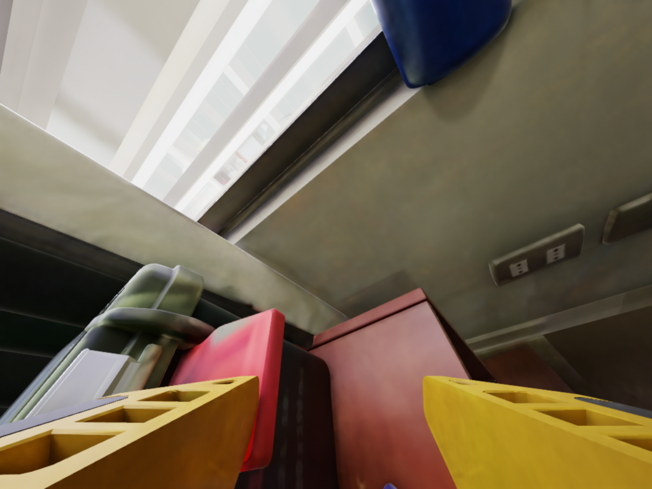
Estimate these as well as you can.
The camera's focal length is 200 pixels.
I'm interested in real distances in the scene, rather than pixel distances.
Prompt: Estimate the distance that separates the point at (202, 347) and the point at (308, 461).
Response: Straight line: 12.3cm.

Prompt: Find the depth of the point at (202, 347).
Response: 10.2cm.

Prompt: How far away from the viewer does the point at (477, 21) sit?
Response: I'd say 12.4cm.

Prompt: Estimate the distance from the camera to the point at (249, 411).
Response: I'd say 6.2cm.

